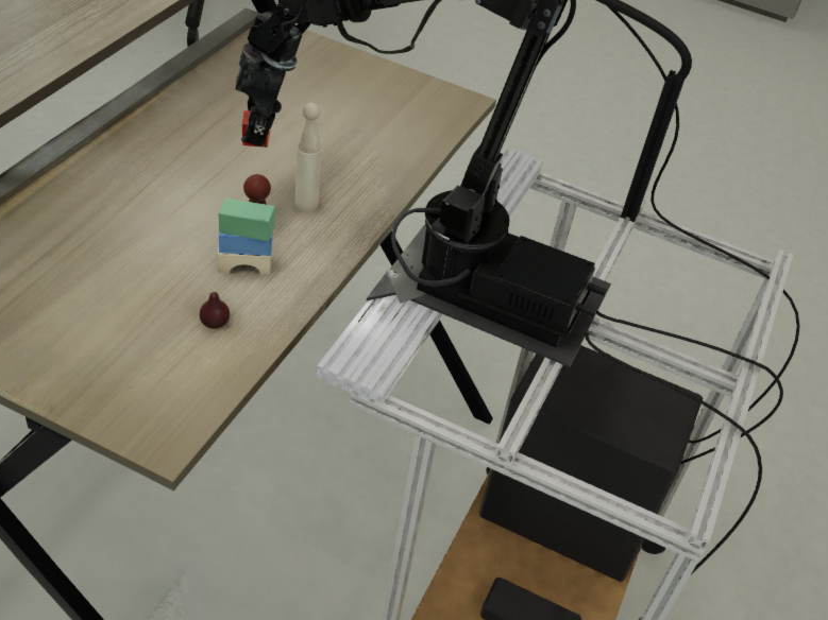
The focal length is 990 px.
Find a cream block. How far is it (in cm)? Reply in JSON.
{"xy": [226, 264], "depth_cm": 114.1}
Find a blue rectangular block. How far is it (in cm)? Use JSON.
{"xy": [246, 248], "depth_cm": 112.8}
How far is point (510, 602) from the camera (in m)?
1.46
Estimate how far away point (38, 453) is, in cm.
102.3
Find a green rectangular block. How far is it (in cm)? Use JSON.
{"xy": [246, 224], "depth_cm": 110.1}
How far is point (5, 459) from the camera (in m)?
1.06
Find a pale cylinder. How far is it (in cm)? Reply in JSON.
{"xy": [311, 176], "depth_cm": 121.4}
